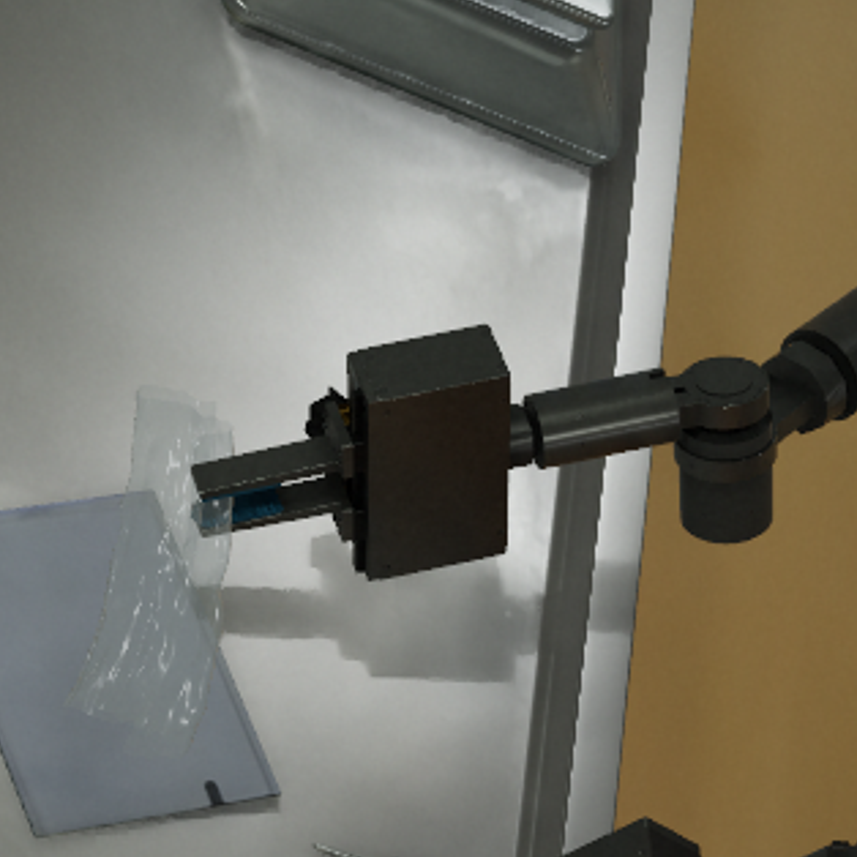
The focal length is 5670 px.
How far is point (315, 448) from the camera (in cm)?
318.4
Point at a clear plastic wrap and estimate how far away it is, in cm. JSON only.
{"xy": [170, 650], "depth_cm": 309.5}
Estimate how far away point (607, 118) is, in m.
3.63
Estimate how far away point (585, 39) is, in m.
3.58
